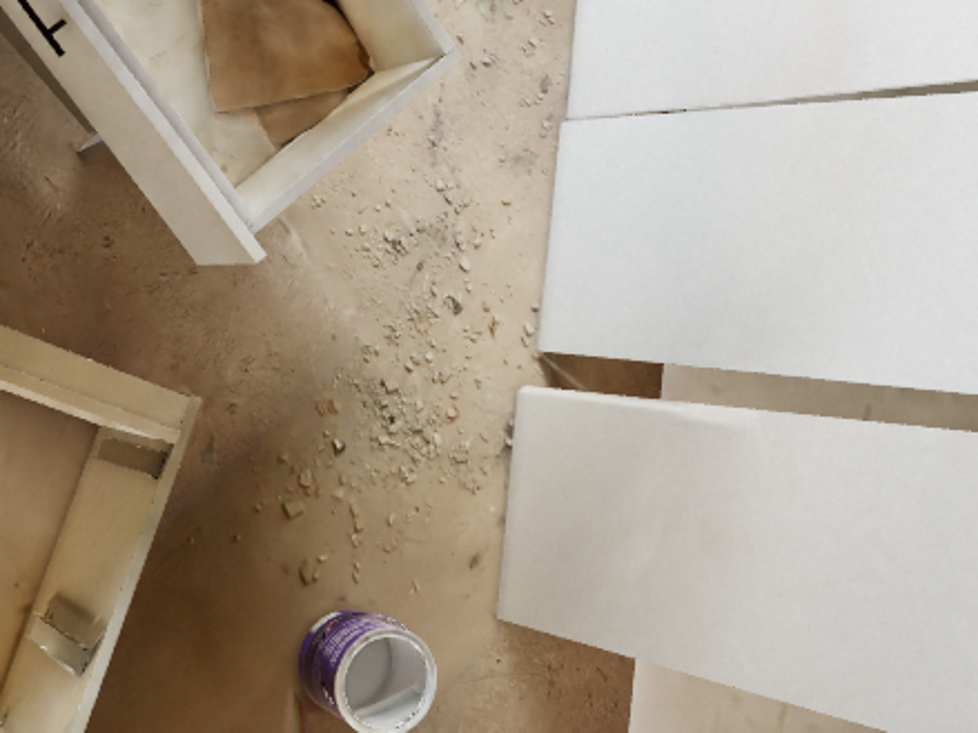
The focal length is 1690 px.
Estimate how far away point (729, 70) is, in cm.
274.6
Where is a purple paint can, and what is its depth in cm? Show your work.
Position in the image: (364, 669)
Edges: (309, 632), (427, 708)
Apparent span = √((427 − 309)² + (708 − 632)²) = 140 px
Physical span ≈ 23.7 cm
Depth = focal length × physical span / apparent span = 1690 × 23.7 / 140 = 286.1 cm
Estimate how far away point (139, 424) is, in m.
2.353
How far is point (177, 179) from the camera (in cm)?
206.1
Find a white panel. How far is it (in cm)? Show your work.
Position in the image: (814, 223)
Edges: (758, 107), (758, 371)
Apparent span = 371 − 107 = 264 px
Physical span ≈ 42.0 cm
Depth = focal length × physical span / apparent span = 1690 × 42.0 / 264 = 268.9 cm
